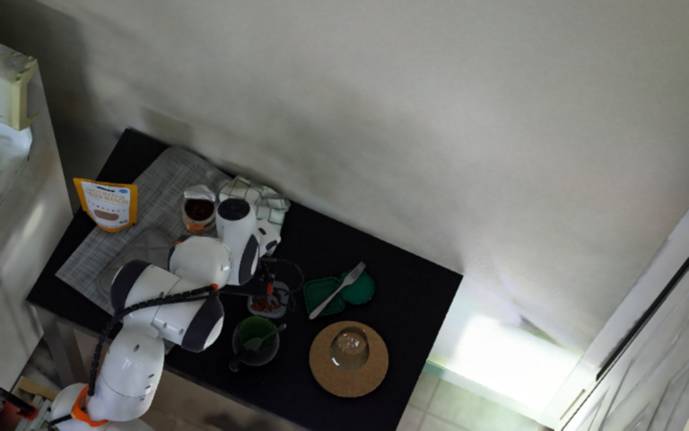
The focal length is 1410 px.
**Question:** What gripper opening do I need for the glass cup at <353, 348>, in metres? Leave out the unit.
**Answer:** 0.09

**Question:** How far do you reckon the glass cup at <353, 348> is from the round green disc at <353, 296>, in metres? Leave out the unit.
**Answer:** 0.13

